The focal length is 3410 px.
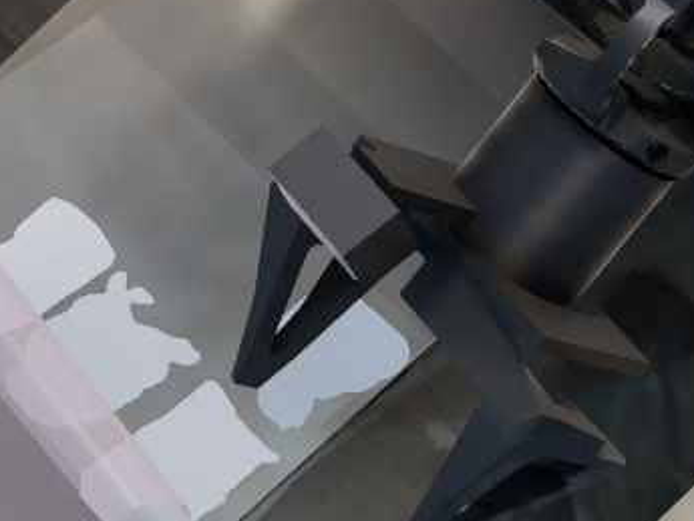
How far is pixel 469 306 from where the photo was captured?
1.085 meters

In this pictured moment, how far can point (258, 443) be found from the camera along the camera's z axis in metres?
1.370

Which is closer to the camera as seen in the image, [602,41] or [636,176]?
[636,176]

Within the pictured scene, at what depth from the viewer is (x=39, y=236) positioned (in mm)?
1414

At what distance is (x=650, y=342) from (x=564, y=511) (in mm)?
85

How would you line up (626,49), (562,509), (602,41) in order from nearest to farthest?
(626,49) < (562,509) < (602,41)

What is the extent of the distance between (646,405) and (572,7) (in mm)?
196

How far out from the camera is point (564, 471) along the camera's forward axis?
1106 millimetres

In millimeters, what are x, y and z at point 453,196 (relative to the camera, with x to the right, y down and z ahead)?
(33, -20, 1070)

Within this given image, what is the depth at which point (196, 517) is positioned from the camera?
135.5 cm

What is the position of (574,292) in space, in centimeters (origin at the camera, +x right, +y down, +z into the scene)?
(7.3, 1.0, 110.3)

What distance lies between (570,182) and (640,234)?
1.162ft

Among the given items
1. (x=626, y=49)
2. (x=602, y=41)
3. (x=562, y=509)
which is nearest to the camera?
(x=626, y=49)

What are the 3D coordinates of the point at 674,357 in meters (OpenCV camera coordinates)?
(0.134, 0.039, 1.397)

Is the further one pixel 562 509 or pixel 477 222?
pixel 562 509

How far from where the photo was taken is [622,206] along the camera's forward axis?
1086 millimetres

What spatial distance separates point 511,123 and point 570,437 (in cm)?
10.2

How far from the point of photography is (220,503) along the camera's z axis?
1358mm

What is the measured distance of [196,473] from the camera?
136.4cm

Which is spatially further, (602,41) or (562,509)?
(602,41)

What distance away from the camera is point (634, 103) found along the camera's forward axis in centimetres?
111.2

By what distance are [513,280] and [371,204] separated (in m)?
0.079
